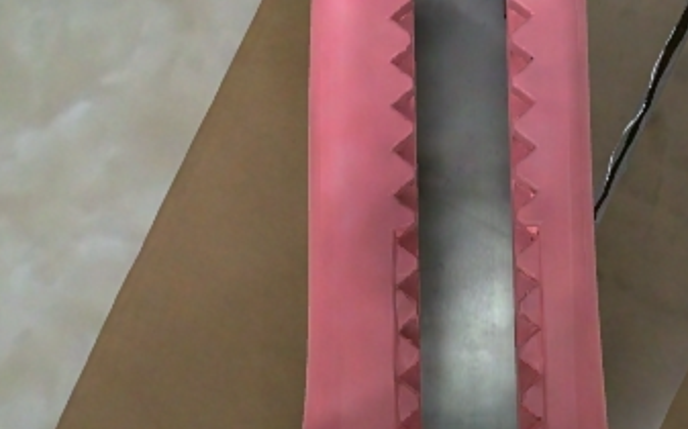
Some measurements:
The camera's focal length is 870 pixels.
Determine whether the point at (x=446, y=84) is positioned at a distance of less than 20 centimeters from the camera. Format: JSON
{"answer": true}
How far into the scene is the point at (x=264, y=336), counting from the camera (centimeters)? Format: JSON
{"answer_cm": 14.3}
From the camera, how far is the point at (x=676, y=92) (centimeters)? Format: JSON
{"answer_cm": 13.1}
For this image, determine the depth of the point at (x=458, y=235). I need it in centimeters. Format: JSON
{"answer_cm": 8.8}
distance from the point at (x=676, y=92) to the point at (x=423, y=205) (centimeters)? Format: JSON
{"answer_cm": 6.4}
